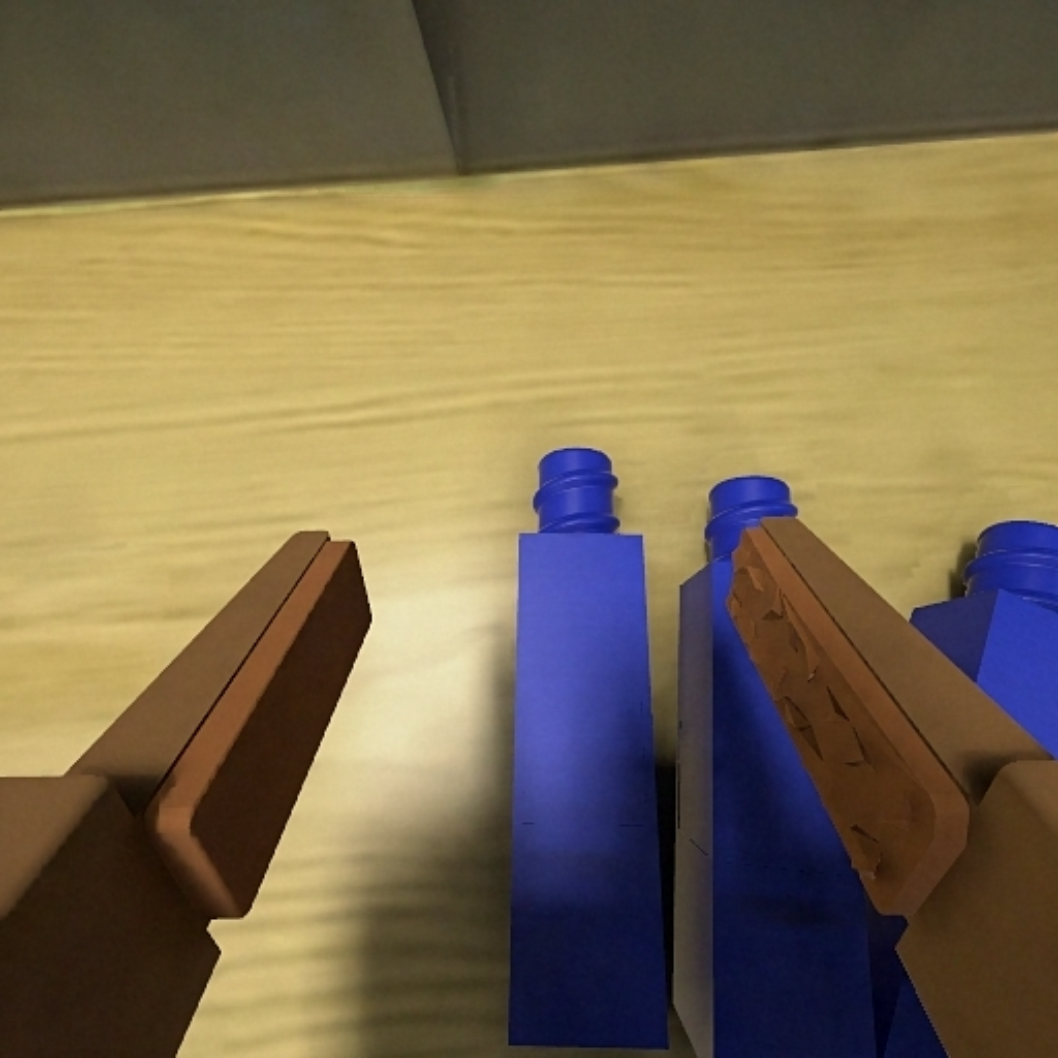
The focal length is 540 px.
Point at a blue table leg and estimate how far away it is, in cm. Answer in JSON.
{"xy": [602, 689], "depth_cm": 11.7}
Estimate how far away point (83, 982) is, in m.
0.03
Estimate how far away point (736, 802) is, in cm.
11.0
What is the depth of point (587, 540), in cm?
12.7
